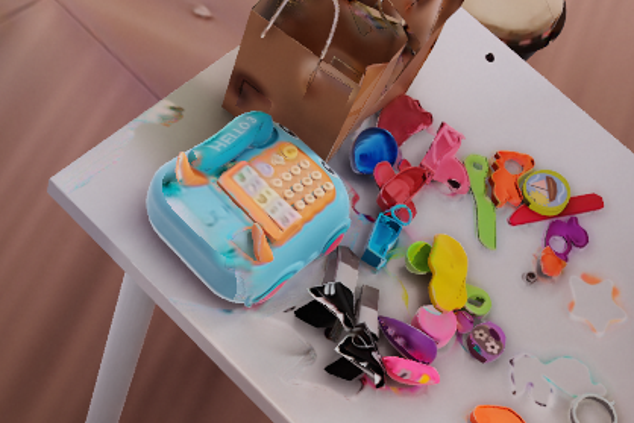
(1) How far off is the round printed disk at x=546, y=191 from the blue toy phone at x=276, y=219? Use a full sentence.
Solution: The real-world distance between the blue toy phone at x=276, y=219 and the round printed disk at x=546, y=191 is approximately 0.32 metres.
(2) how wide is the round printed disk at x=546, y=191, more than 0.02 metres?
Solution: Yes.
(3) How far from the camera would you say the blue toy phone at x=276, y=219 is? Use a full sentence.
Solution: The distance from the camera to the blue toy phone at x=276, y=219 comes out to 1.15 metres.
